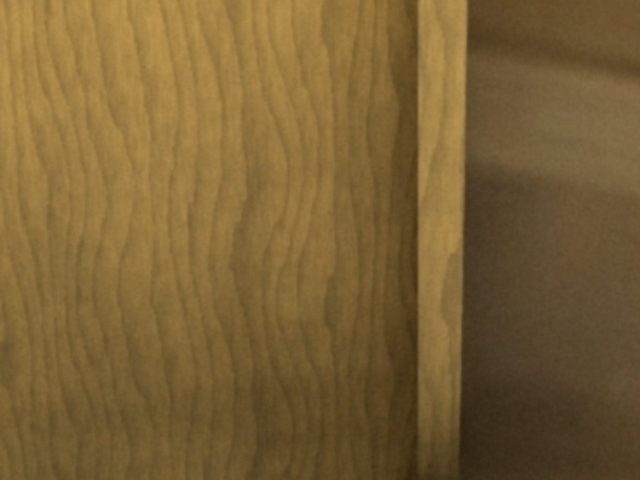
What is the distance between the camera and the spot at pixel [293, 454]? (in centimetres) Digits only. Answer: 15.8
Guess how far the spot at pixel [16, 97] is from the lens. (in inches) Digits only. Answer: 6.0
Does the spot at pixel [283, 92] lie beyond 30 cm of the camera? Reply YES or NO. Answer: NO
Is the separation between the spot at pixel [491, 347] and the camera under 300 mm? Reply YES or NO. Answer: YES
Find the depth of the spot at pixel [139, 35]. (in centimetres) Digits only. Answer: 14.6
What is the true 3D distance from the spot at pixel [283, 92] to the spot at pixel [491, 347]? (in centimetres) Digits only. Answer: 8.6
